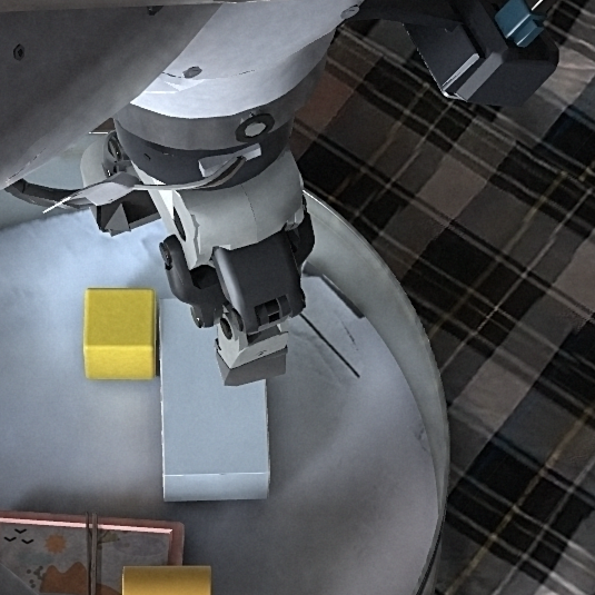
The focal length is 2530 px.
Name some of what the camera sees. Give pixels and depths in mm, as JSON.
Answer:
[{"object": "yellow block", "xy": [110, 317], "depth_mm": 972}]

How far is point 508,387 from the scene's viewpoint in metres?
1.002

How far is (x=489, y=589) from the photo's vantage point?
3.150ft

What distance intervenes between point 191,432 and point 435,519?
0.325 ft

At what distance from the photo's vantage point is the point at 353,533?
96.4 cm

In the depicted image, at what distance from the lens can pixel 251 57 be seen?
2.199ft

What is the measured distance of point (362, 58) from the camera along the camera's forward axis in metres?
1.074

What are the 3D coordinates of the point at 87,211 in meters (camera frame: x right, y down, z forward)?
(-0.085, -0.035, 1.020)

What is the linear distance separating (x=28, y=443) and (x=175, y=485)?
0.064 m

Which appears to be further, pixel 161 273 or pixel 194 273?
pixel 161 273

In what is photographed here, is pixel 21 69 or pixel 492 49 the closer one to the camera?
pixel 21 69

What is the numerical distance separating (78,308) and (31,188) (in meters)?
0.252

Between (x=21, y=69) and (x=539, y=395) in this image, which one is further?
(x=539, y=395)

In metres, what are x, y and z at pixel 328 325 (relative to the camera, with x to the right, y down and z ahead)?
(0.012, 0.011, 1.002)

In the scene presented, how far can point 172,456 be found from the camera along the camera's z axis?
0.948 meters

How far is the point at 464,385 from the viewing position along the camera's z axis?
39.43 inches

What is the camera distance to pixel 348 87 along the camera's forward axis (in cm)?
106.7

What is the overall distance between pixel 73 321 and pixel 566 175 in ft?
0.705
